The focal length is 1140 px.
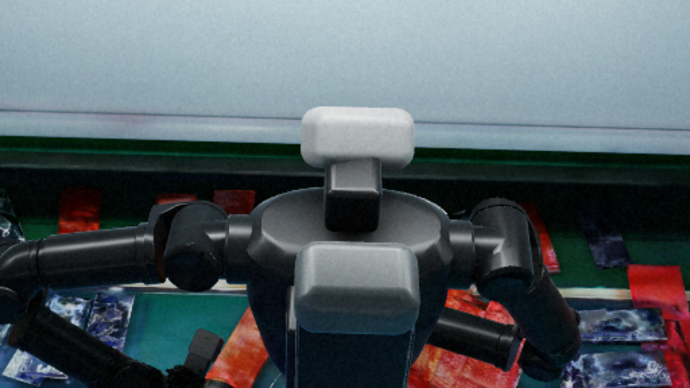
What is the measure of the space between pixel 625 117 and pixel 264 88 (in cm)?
63.8

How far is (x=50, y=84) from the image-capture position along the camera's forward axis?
6.420 ft

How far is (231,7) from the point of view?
6.018 feet

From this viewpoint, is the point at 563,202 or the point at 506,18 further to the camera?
the point at 563,202

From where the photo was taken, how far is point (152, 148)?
2590 mm

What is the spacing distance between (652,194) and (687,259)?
0.625 feet

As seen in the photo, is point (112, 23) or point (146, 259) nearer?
point (146, 259)

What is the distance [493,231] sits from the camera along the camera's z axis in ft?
5.537

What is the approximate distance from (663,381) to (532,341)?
1.705 ft

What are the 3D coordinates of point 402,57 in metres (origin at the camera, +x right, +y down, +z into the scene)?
(0.096, -0.229, 1.913)

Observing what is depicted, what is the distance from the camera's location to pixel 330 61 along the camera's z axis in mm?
1920

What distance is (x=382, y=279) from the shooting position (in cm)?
139.6

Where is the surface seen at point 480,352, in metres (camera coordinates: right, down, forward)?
(0.234, 0.274, 1.978)

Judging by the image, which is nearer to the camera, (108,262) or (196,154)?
(108,262)

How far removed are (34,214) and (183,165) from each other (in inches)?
13.47

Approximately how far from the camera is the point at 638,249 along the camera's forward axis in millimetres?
2468

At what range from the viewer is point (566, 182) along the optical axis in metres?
2.588
